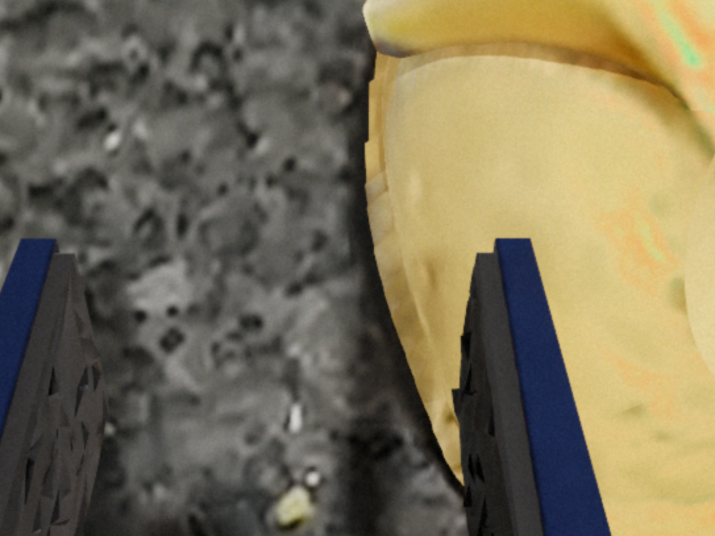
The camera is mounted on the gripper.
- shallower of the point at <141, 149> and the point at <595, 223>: point at <595, 223>
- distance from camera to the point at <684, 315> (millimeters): 134
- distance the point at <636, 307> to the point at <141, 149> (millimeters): 115
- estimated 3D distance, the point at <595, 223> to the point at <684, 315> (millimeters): 16
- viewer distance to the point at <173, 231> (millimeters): 212
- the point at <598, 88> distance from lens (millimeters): 128
